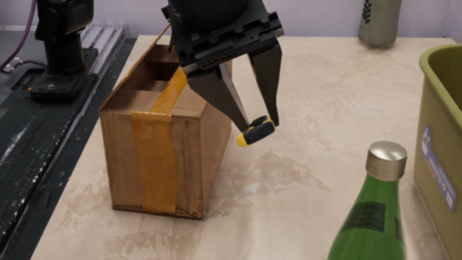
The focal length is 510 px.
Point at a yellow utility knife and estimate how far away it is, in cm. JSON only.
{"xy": [263, 129], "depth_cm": 38.1}
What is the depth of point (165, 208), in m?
0.597
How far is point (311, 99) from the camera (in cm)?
87.6
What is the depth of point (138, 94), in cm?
58.1
